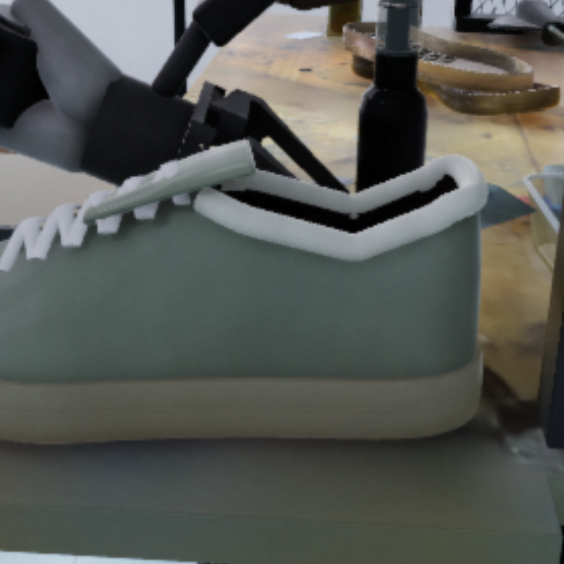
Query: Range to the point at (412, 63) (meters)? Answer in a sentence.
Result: From the lens, the point at (412, 63) is about 0.592 m away.
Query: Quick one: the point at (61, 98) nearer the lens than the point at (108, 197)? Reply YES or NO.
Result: NO.
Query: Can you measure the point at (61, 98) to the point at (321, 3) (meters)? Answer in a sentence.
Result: distance from the point at (61, 98) to the point at (321, 3) is roughly 0.752 m
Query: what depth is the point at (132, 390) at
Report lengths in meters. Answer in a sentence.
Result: The point at (132, 390) sits 0.449 m from the camera.
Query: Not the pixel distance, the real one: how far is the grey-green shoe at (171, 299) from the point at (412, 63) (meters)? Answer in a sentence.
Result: The grey-green shoe at (171, 299) and the point at (412, 63) sit about 0.220 m from each other.
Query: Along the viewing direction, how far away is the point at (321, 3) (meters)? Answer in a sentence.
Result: From where the picture was taken, the point at (321, 3) is about 1.299 m away.
